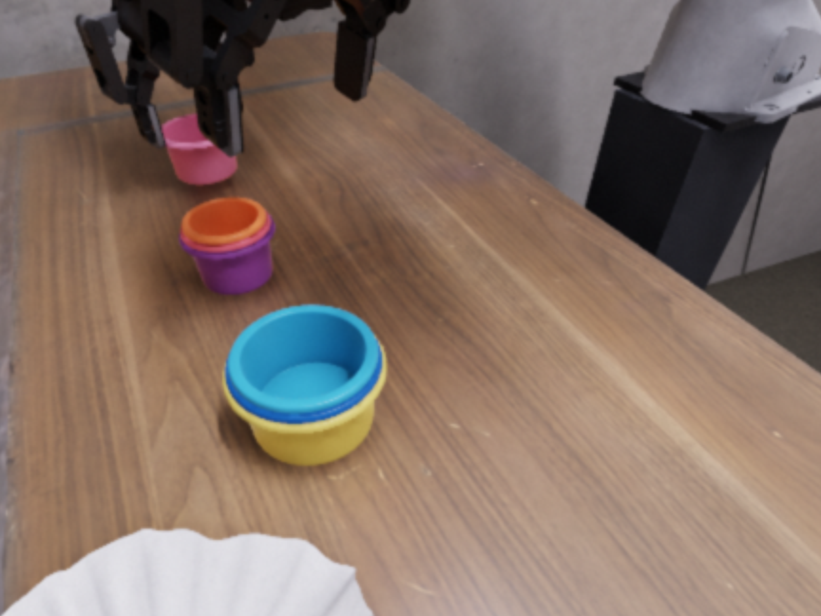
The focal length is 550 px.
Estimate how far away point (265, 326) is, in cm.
30.2
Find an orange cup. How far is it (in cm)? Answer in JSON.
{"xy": [211, 219], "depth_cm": 41.1}
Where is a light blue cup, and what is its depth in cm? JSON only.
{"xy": [278, 356], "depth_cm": 32.0}
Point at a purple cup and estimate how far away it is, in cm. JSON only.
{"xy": [229, 269], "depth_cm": 38.8}
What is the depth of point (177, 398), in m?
0.338
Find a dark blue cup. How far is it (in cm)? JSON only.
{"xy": [257, 411], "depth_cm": 26.3}
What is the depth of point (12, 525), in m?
0.280
